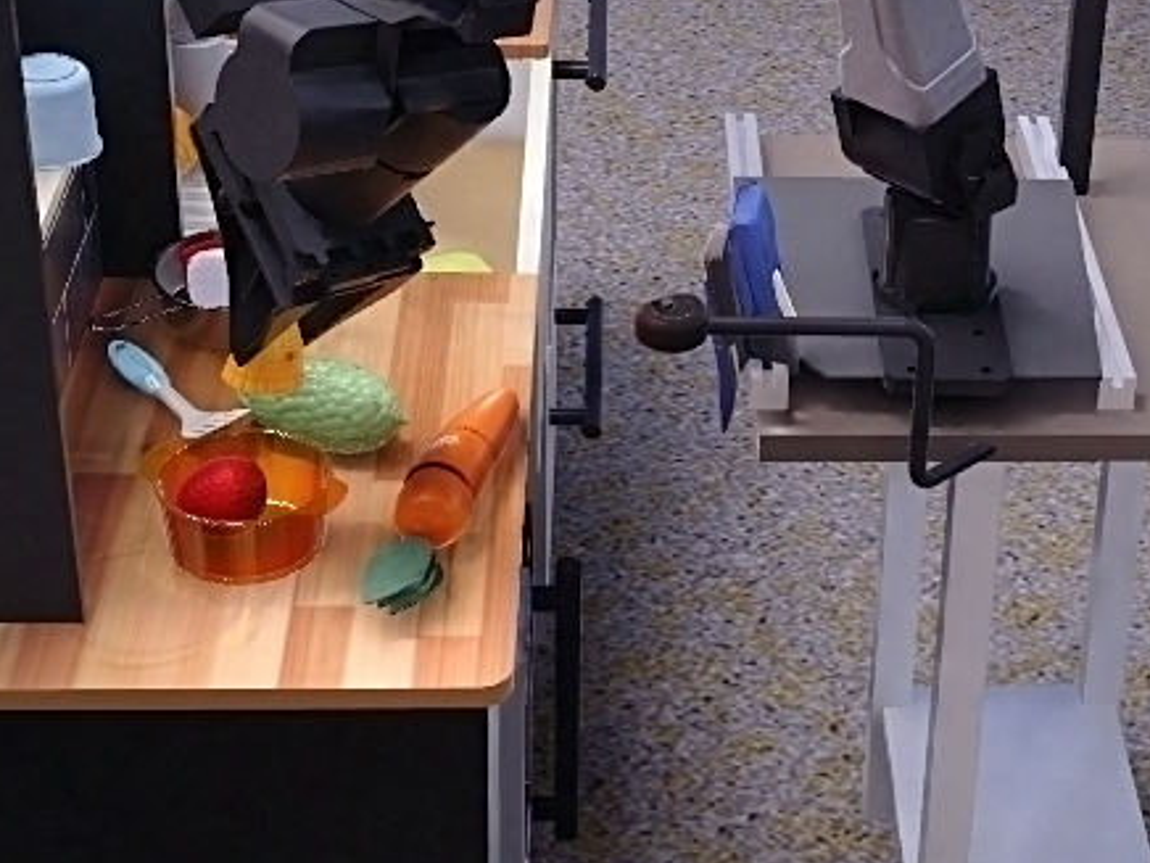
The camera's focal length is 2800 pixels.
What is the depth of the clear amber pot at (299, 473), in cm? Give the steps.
Physical size ≈ 8.3 cm
Opposite edges: (166, 532), (334, 469)
Apparent size = √((334 - 166)² + (532 - 469)²) = 179 px
Distance = focal length · physical size / apparent size = 2800 · 8.3 / 179 = 129.8 cm
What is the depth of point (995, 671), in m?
2.18
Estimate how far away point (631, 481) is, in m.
2.39
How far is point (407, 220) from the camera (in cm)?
129.3
